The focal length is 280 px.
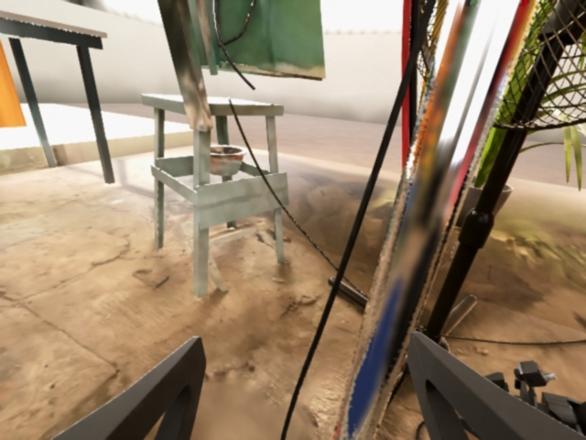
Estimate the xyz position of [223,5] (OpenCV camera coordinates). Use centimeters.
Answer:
(-13.5, -41.8, 54.6)

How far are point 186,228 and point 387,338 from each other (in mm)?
1228

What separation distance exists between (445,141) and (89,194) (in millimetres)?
1910

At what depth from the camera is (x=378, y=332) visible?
186mm

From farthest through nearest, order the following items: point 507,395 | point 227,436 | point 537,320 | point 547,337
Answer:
point 537,320, point 547,337, point 227,436, point 507,395

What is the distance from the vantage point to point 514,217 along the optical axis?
1544 millimetres

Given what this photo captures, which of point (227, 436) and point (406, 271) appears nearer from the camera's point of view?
point (406, 271)

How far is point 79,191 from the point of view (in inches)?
64.25

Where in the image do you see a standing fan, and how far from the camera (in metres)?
(547, 61), 0.442 metres

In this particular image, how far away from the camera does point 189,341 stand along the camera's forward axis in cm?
9.6

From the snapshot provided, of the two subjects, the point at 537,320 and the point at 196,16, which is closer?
the point at 196,16

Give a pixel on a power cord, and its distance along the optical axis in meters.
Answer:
[407, 76], 0.195 meters

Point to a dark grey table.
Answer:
[9, 22]

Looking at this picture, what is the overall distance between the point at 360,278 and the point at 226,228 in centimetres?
64.9

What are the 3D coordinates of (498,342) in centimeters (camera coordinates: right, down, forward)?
(56.3, 33.5, 76.5)

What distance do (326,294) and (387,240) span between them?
2.600ft

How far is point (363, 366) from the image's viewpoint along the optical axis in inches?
7.97

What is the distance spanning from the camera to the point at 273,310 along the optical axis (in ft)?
2.76

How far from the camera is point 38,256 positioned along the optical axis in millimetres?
1012

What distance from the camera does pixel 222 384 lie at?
621 mm
